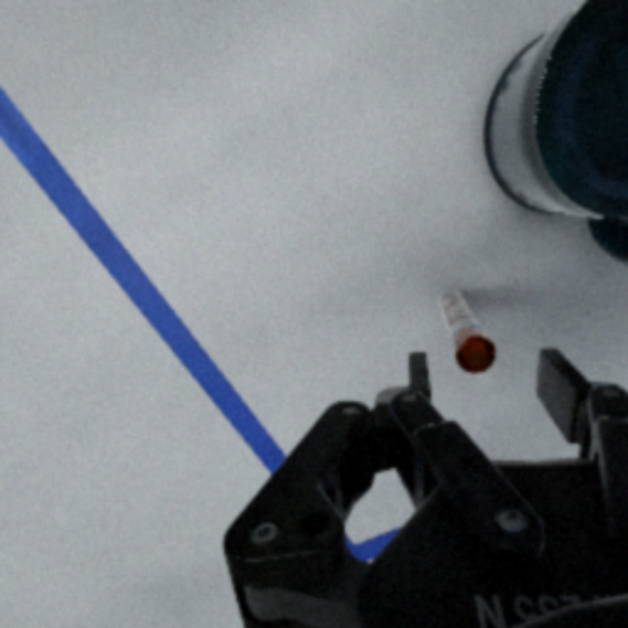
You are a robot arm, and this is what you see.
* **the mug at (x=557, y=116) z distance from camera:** 157 millimeters.
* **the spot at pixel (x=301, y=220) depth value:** 290 millimeters.
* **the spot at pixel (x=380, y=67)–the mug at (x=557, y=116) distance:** 128 millimeters.
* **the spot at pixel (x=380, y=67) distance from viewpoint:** 251 millimeters.
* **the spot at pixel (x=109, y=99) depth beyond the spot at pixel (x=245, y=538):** 218 millimeters.
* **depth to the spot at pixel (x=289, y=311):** 313 millimeters.
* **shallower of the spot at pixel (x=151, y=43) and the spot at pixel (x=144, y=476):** The spot at pixel (x=151, y=43).
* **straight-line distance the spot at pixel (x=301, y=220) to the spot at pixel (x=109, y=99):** 137 millimeters.
